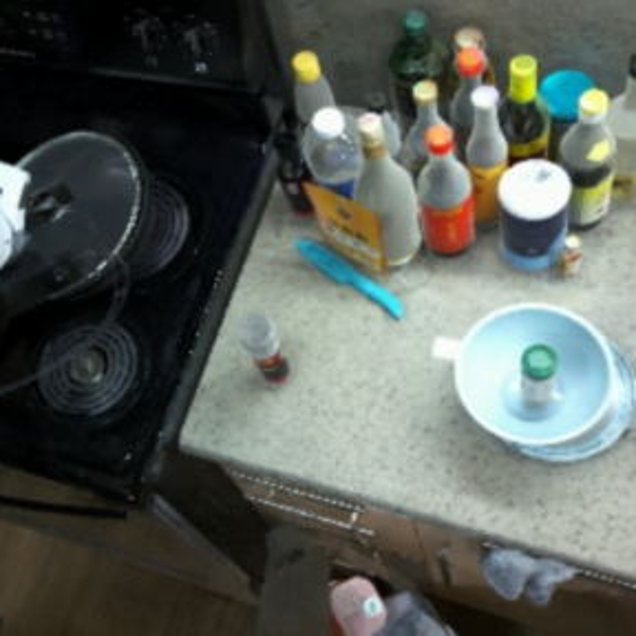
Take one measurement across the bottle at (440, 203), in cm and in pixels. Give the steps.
True size ≈ 6.6 cm
Opposite edges: (419, 204), (472, 202)
Size in pixels = √((472 - 419)² + (204 - 202)²) = 53 px
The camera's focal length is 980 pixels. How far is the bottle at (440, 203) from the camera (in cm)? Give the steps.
Distance = focal length × true size / size in pixels = 980 × 6.6 / 53 = 122.0 cm
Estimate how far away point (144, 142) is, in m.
1.53
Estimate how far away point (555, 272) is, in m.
1.32
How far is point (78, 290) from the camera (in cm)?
137.0
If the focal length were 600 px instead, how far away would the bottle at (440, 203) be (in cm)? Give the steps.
Distance = focal length × true size / size in pixels = 600 × 6.6 / 53 = 74.7 cm
